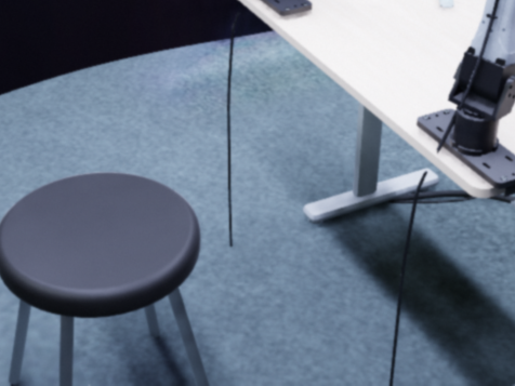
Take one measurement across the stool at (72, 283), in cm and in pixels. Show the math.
Physical size: about 28.5 cm
Edges: (7, 287), (188, 276)
Size in the image = sqrt((188 - 7)^2 + (287 - 276)^2) = 181 px
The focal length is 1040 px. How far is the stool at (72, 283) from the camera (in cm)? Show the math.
Distance from the camera = focal length * physical size / size in the image = 1040 * 28.5 / 181 = 163.8 cm
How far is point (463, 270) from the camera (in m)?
2.265
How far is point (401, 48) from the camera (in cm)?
184.9
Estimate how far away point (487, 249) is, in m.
2.325
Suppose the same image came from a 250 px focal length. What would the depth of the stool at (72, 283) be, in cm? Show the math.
Distance from the camera = focal length * physical size / size in the image = 250 * 28.5 / 181 = 39.4 cm
